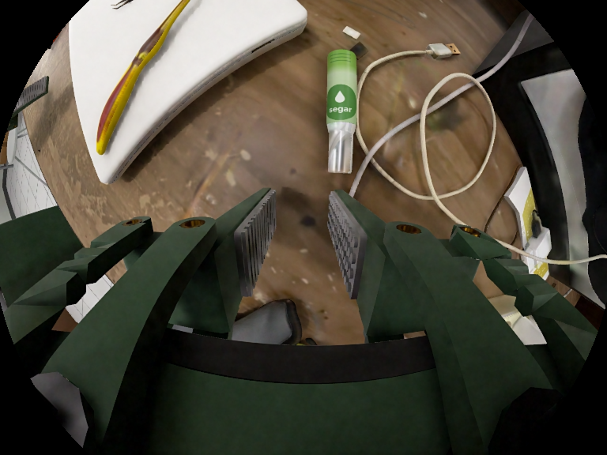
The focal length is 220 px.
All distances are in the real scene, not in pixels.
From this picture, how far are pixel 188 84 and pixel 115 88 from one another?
5.7 cm

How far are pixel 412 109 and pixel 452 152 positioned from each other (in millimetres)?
48

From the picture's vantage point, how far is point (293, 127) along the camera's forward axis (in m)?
0.135

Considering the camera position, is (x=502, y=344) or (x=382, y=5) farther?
(x=382, y=5)

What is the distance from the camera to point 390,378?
0.054 ft

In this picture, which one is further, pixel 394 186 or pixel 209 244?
pixel 394 186

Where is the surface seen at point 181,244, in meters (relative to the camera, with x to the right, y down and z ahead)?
(-0.022, 0.003, 0.034)

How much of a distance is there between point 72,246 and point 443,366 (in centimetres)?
56.4

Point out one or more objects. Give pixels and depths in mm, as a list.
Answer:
- white phone charger [541,249]: 134 mm
- cream usb cable [451,76]: 89 mm
- pale lilac cord [400,128]: 119 mm
- green tube [347,104]: 112 mm

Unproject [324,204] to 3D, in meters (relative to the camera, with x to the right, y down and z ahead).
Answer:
(0.015, -0.016, 0.149)

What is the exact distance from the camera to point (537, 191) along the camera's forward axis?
0.130 m

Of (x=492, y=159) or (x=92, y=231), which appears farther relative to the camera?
(x=92, y=231)

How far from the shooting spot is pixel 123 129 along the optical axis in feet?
0.335

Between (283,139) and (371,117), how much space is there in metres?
0.063

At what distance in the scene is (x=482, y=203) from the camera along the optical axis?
14.6cm

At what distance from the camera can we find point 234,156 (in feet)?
0.458

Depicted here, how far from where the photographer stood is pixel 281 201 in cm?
14.8

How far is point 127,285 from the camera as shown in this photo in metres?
0.021
